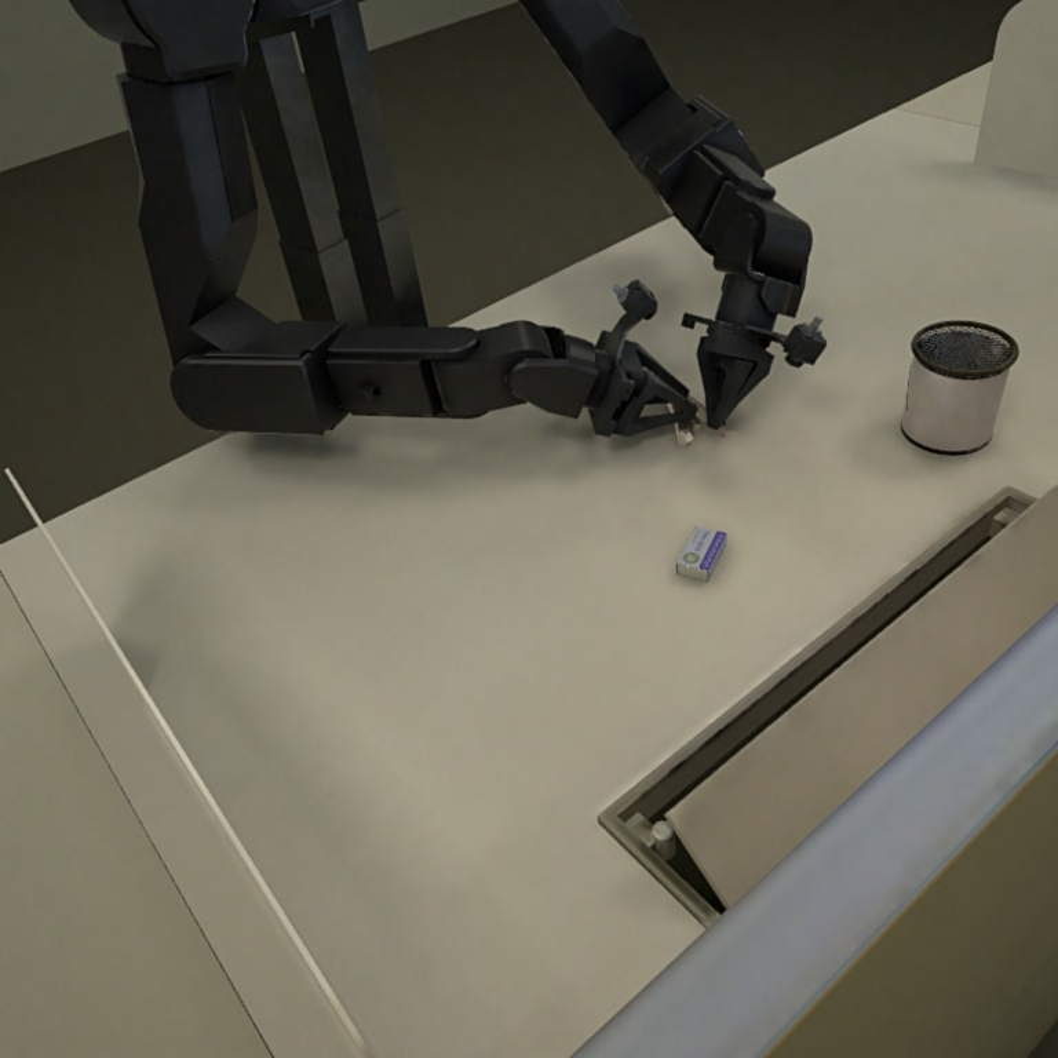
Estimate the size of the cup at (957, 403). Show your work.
True span ≈ 12.7 cm
Edges: (951, 455), (968, 321)
Apparent span = √((968 - 951)² + (455 - 321)²) = 135 px
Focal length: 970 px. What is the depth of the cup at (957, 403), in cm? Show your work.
Depth = focal length · true span / apparent span = 970 · 12.7 / 135 = 91.3 cm
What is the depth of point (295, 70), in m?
1.013
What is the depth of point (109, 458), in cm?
242.1
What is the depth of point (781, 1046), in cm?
30.7
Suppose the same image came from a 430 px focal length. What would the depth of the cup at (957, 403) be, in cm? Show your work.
Depth = focal length · true span / apparent span = 430 · 12.7 / 135 = 40.5 cm
